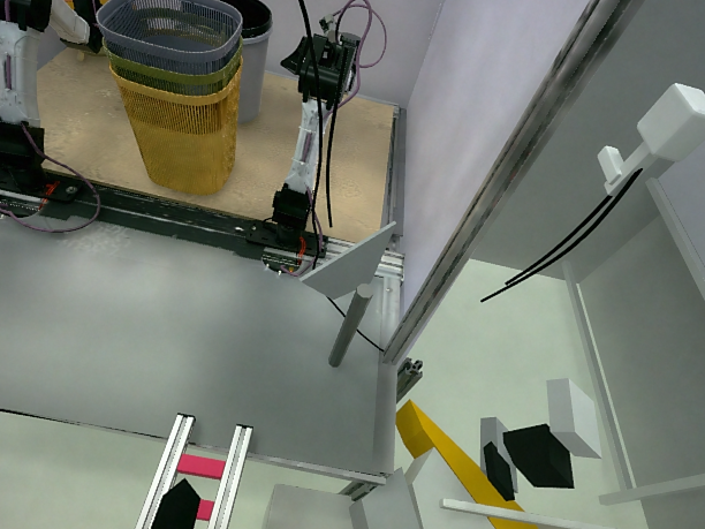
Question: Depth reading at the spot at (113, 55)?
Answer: approximately 76.7 cm

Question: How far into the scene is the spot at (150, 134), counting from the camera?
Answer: approximately 90.5 cm

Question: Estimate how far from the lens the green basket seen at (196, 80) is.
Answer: approximately 78.9 cm

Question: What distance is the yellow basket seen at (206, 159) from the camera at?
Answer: approximately 96.2 cm

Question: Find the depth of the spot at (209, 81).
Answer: approximately 80.4 cm

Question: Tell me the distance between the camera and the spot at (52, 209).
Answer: approximately 93.2 cm

